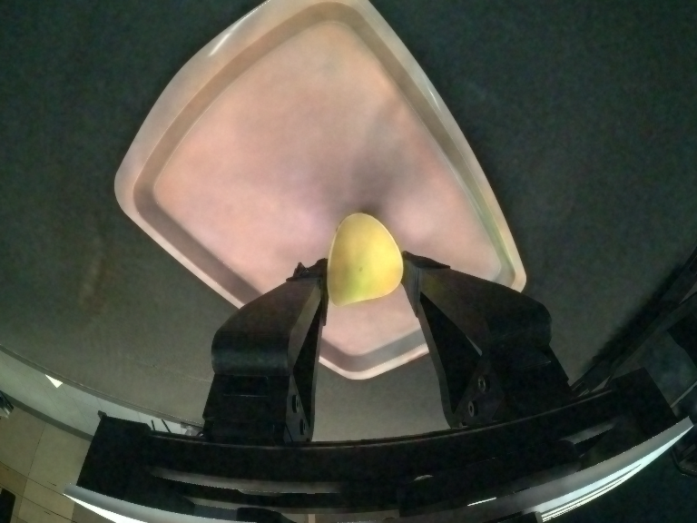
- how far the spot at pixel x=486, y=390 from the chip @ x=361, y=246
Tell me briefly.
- Close to 82 mm.
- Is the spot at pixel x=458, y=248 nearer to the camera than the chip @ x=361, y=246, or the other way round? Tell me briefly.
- The chip @ x=361, y=246 is closer to the camera.
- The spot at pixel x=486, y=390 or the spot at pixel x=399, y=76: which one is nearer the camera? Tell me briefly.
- The spot at pixel x=486, y=390, I think.
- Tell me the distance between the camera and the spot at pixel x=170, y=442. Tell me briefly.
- Looks like 56 mm.
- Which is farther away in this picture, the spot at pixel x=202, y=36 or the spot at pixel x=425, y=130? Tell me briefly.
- The spot at pixel x=425, y=130, it's more distant.
